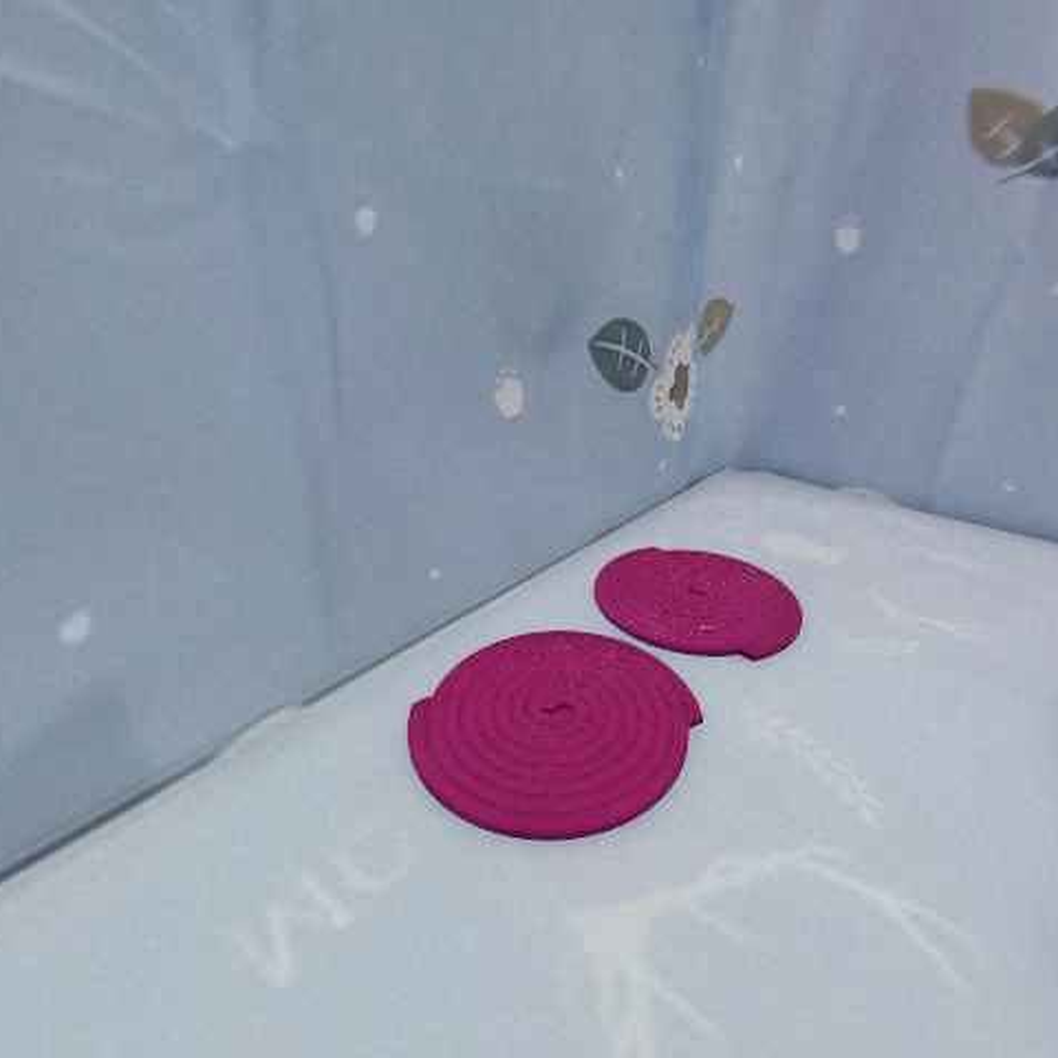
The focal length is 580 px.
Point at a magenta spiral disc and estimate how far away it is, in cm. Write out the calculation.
Position in the image: (627, 732)
Edges: (407, 736), (689, 736)
Apparent span = 689 - 407 = 282 px
Actual span: about 11.9 cm
Depth = focal length * actual span / apparent span = 580 * 11.9 / 282 = 24.5 cm
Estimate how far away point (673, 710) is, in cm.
26.2
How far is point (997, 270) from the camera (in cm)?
43.2
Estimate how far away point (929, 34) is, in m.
0.411
